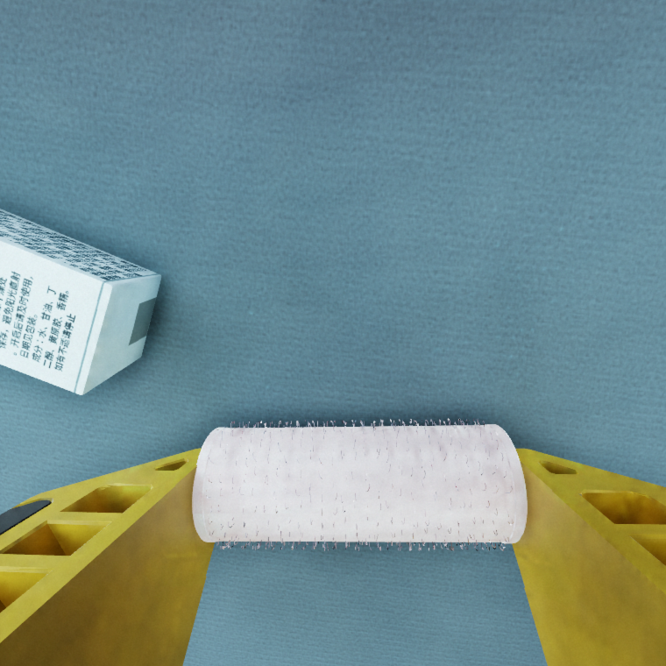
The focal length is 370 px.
Find the distance between point (451, 204) and the white carton @ (75, 327). (Unit: meters) Answer: 0.085
Out of point (166, 68) and point (5, 466), which is closer in? Answer: point (166, 68)
Point (251, 387) and point (252, 56): which of them is farther from the lens? Answer: point (251, 387)
